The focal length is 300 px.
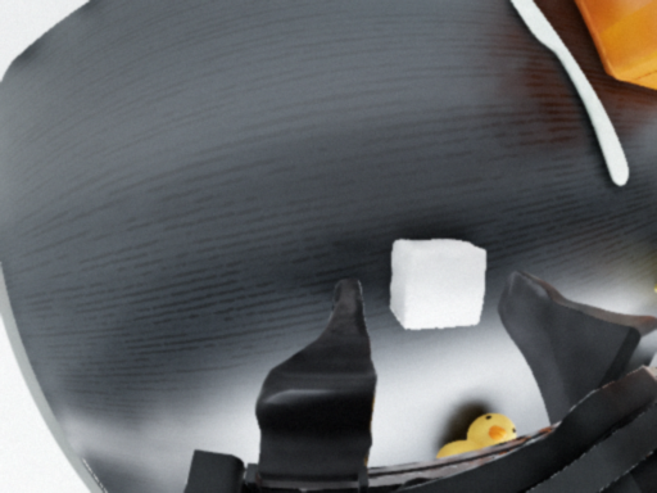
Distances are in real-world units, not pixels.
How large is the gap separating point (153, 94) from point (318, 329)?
0.473 feet

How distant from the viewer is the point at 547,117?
0.126 m

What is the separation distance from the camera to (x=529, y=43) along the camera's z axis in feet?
0.398

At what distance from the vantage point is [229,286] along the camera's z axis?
13.4 centimetres

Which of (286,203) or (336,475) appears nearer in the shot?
(336,475)

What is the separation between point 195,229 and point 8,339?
0.201 meters

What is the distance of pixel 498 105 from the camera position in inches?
4.95

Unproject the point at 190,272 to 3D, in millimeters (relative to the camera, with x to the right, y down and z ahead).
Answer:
(-65, 12, 133)

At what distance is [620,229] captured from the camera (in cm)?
13.3

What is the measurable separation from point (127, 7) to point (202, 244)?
0.162m

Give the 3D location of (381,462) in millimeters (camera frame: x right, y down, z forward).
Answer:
(31, 127, 146)

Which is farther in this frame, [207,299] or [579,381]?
[207,299]

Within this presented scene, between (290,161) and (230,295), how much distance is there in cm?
6.7

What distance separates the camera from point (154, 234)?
131mm

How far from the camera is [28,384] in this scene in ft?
0.452

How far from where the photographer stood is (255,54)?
123 millimetres

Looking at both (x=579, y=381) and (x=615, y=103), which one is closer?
(x=579, y=381)
